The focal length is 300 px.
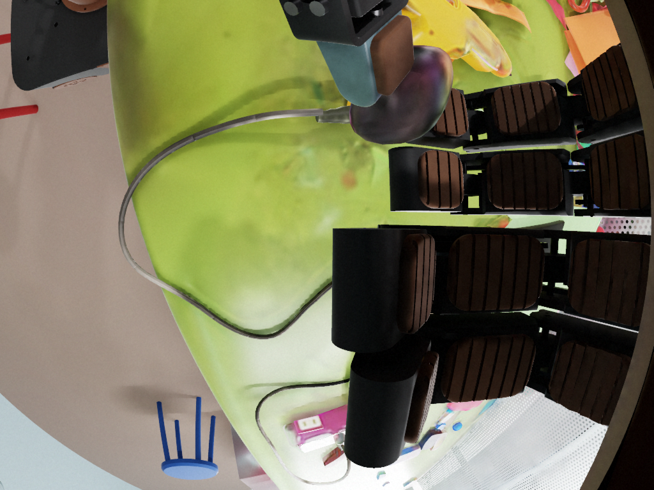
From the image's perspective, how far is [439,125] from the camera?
0.281 ft

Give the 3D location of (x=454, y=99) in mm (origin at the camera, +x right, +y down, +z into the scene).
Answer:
(43, -49, 85)

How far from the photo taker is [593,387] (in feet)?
0.14

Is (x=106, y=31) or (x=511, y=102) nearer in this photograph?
(x=511, y=102)

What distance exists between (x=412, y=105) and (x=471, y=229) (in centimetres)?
3.9

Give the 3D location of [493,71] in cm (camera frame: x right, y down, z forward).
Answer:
(12.2, -12.8, 16.6)

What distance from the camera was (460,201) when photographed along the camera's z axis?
85 mm

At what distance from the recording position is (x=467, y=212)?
0.303 feet

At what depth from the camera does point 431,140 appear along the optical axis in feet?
0.30

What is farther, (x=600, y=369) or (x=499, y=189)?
(x=499, y=189)

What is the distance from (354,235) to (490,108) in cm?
8.3

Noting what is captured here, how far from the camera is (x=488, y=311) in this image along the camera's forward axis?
6.3cm

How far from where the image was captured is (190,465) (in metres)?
1.12

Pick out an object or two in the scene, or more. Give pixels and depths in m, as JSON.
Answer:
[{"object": "purple power strip", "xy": [301, 436], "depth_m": 0.336}, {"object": "glue gun cable", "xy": [133, 184], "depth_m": 0.146}, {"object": "stool", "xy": [184, 465], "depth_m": 1.107}]

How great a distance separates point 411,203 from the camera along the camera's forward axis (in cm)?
8.3

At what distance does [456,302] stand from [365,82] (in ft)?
0.19

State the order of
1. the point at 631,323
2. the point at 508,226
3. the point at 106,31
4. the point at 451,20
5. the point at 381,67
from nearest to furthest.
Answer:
the point at 631,323, the point at 381,67, the point at 451,20, the point at 508,226, the point at 106,31

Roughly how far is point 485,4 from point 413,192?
188 mm
